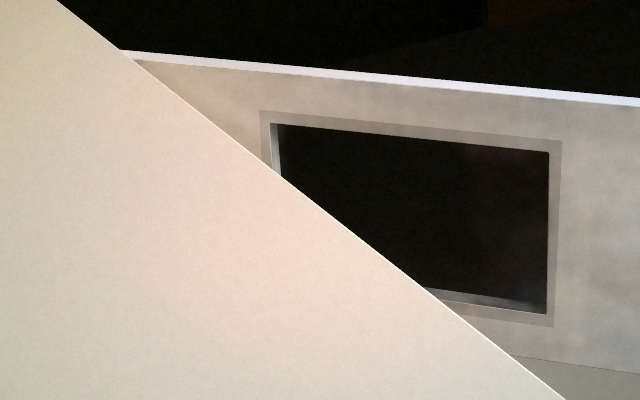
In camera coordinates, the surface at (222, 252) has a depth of 0.459 m.
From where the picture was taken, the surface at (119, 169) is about 0.518 m away.
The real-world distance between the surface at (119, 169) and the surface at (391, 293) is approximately 0.130 m.
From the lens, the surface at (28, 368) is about 0.406 m away.
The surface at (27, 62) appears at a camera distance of 0.616 m.
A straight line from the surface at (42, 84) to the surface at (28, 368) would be 0.211 m long.
